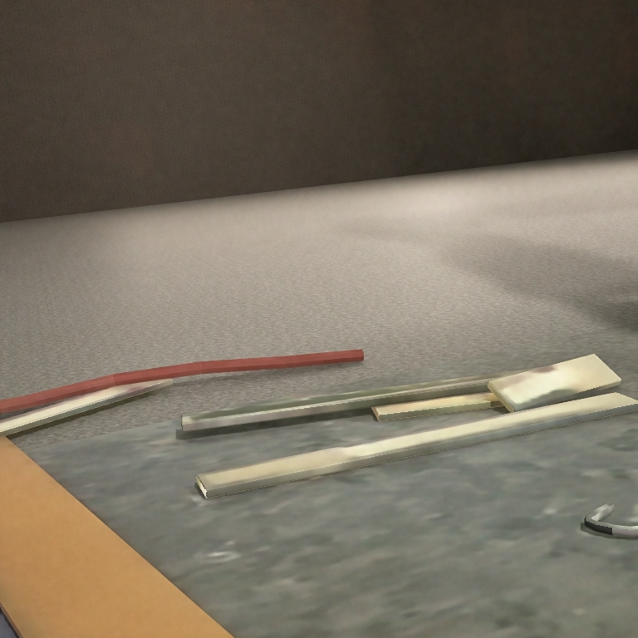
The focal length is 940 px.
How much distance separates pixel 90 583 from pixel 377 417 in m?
0.23

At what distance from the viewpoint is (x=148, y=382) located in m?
0.66

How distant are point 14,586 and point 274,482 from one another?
0.14 meters

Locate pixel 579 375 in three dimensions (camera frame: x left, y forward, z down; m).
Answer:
(-0.157, 0.567, 0.034)

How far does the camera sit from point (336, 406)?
1.816ft

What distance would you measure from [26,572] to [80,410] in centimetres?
23.6

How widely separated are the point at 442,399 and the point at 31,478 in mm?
238

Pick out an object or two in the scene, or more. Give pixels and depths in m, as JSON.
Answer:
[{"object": "long thin strip", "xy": [265, 413], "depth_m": 0.548}, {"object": "thin cream strip", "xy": [422, 409], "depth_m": 0.547}, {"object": "short cream strip", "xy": [596, 374], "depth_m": 0.571}, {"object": "red cable", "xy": [331, 359], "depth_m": 0.684}]

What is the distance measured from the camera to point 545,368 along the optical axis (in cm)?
56.6

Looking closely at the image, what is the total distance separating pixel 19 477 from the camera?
1.629 feet

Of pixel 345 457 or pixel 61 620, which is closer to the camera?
pixel 61 620

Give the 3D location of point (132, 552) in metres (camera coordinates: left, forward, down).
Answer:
(0.077, 0.390, 0.097)

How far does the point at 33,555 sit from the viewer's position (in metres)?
0.40

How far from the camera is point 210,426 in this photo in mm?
544

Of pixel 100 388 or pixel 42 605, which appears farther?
pixel 100 388

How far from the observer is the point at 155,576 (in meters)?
0.36

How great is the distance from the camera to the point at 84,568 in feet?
1.24

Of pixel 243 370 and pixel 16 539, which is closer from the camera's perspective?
pixel 16 539
